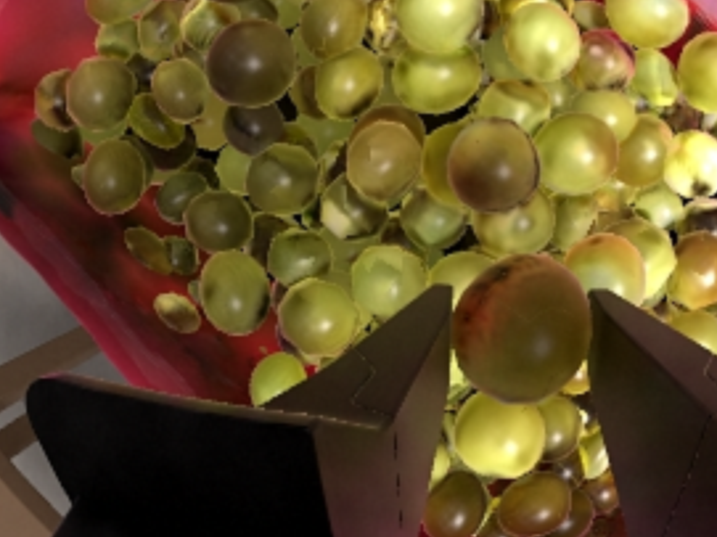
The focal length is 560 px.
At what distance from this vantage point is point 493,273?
97mm

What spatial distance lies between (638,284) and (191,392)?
159mm

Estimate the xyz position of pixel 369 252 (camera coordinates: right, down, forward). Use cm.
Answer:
(0.4, -0.6, 20.6)

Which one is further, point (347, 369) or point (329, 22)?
point (329, 22)

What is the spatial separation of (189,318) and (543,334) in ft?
0.524

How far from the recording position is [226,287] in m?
0.203

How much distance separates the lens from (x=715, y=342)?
198 millimetres

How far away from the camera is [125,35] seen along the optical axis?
0.724ft

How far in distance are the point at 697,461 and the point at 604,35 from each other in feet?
0.589

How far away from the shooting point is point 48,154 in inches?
8.79

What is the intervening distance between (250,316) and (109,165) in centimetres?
8.2

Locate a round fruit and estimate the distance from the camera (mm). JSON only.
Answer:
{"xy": [522, 326], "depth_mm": 89}

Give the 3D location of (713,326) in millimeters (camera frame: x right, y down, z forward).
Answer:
(146, 29, 200)

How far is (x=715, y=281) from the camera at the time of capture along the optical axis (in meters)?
0.189

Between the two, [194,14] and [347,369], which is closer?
[347,369]

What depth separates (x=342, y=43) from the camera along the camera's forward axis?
19.1 centimetres

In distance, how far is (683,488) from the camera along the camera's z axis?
2.32 inches

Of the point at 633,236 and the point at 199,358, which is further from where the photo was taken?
the point at 199,358
